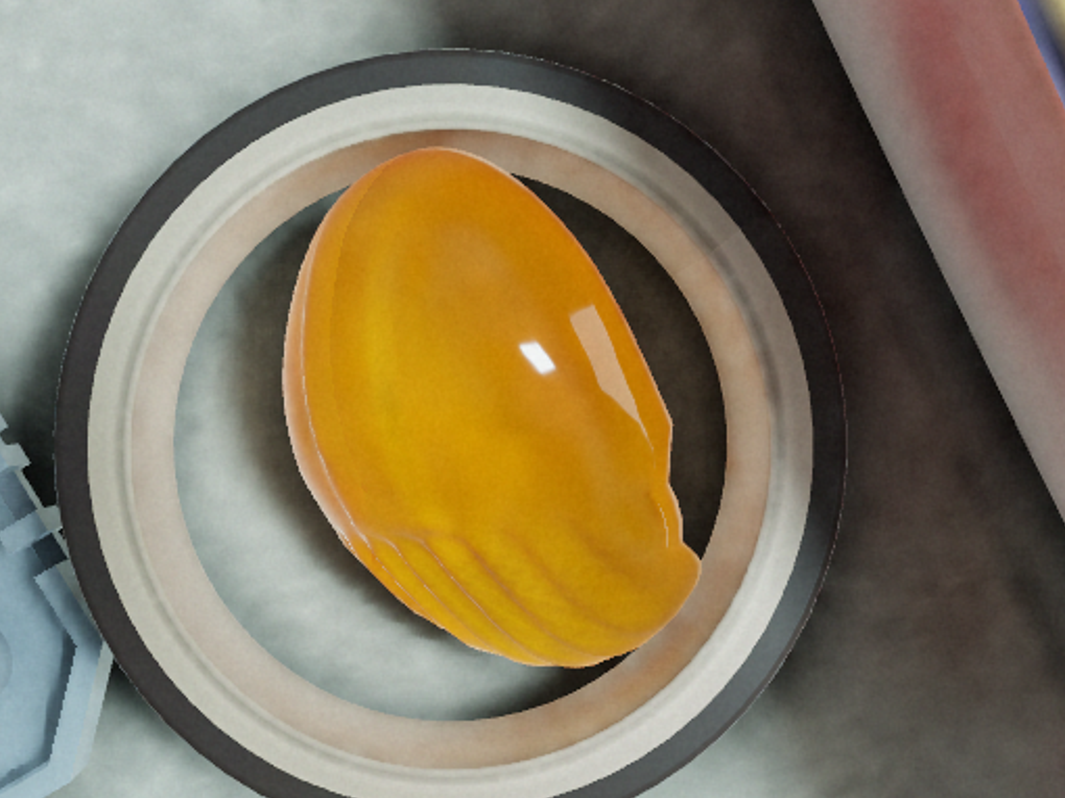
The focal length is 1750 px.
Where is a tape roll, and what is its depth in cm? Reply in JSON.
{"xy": [132, 364], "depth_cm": 10.7}
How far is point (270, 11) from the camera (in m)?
0.123
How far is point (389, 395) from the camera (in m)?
0.102
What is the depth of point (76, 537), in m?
0.108
